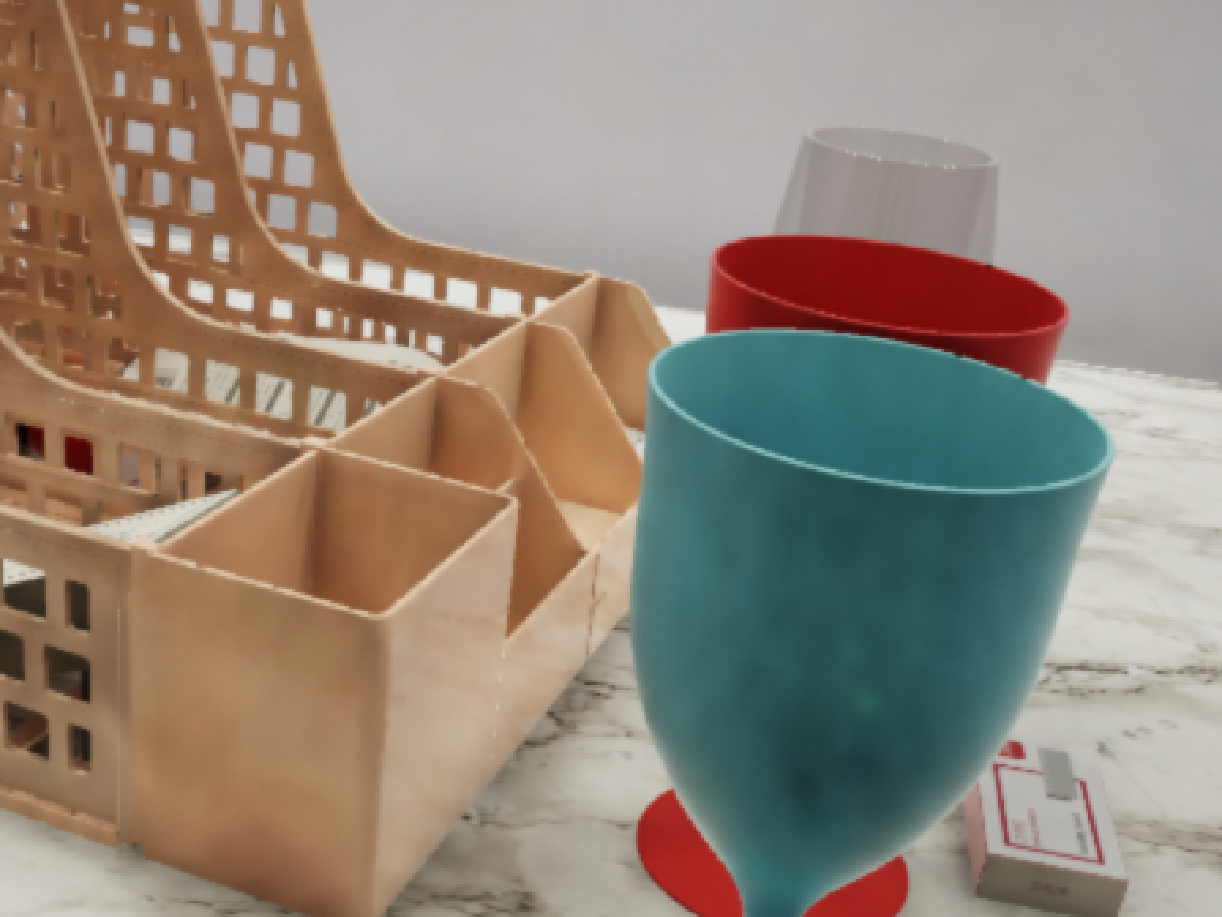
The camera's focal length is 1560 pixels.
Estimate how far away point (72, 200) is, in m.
0.54
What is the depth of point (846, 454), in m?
0.33
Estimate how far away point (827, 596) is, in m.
0.26
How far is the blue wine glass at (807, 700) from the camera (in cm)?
28.0
